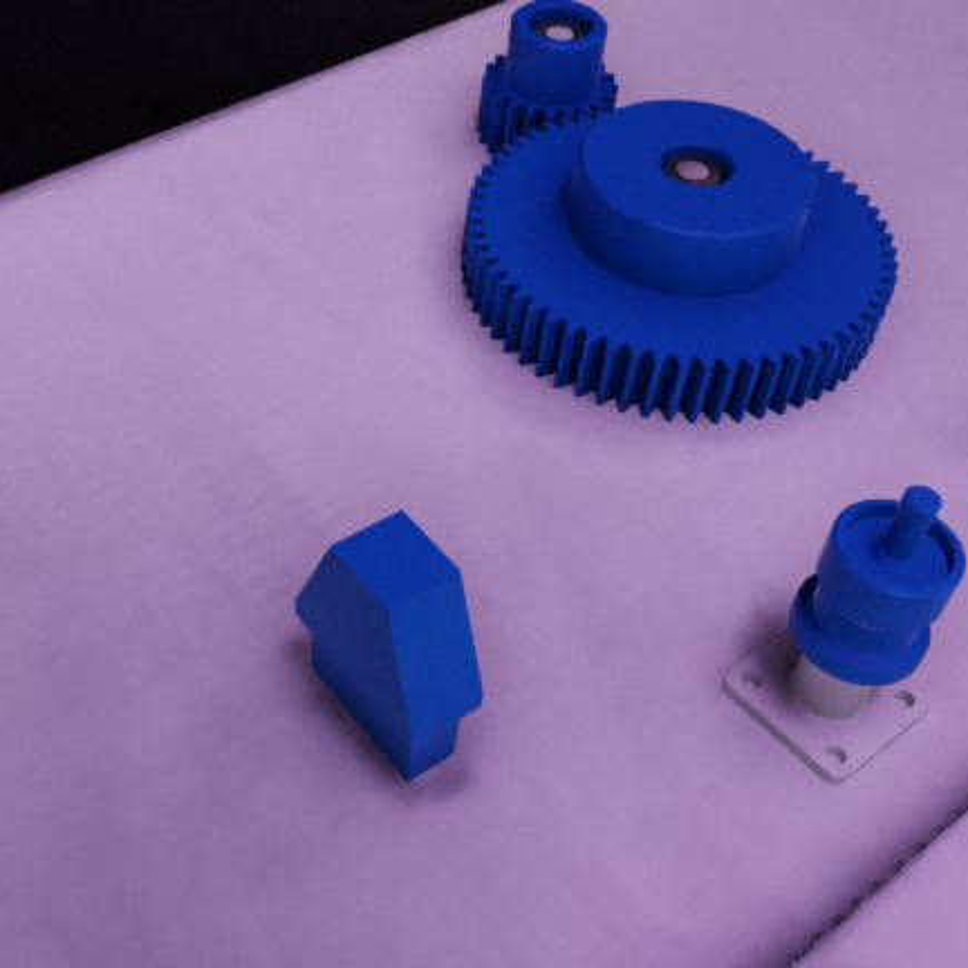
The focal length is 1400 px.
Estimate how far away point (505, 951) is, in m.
0.139
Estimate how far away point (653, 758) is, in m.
0.155
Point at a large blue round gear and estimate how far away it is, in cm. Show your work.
Location: (684, 310)
Edges: (463, 238), (895, 282)
Span in the image = sqrt((895 - 463)**2 + (282 - 238)**2) = 434 px
Actual span ~ 6.1 cm
Distance = focal length * actual span / span in the image = 1400 * 6.1 / 434 = 19.7 cm
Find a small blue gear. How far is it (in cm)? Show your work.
Location: (520, 75)
Edges: (482, 89), (604, 44)
Span in the image = sqrt((604 - 482)**2 + (89 - 44)**2) = 130 px
Actual span ~ 2.0 cm
Distance = focal length * actual span / span in the image = 1400 * 2.0 / 130 = 21.5 cm
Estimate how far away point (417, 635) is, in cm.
13.7
